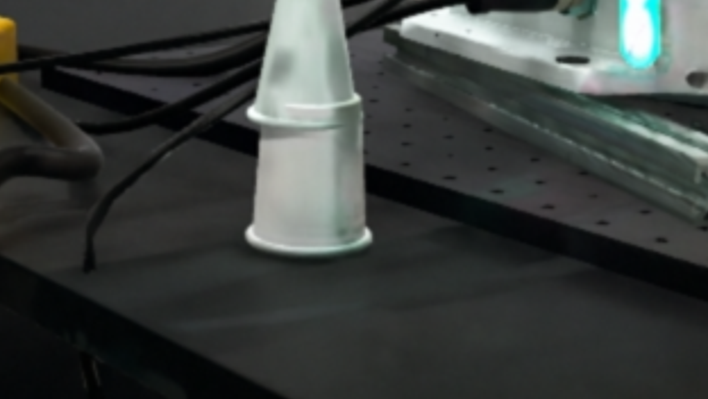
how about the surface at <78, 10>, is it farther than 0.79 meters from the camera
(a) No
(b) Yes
b
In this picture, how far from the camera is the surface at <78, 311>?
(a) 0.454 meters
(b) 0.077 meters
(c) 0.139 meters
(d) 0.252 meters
a
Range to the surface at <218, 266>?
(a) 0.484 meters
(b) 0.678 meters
a
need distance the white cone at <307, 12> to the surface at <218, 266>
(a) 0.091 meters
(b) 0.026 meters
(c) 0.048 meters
a
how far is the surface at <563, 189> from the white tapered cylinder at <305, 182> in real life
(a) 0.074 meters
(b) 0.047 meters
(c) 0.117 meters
c
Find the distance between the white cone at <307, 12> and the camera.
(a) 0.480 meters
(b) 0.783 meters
a
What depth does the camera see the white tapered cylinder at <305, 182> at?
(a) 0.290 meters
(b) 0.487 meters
b
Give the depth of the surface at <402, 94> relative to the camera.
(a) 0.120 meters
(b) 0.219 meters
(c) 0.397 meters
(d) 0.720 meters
d
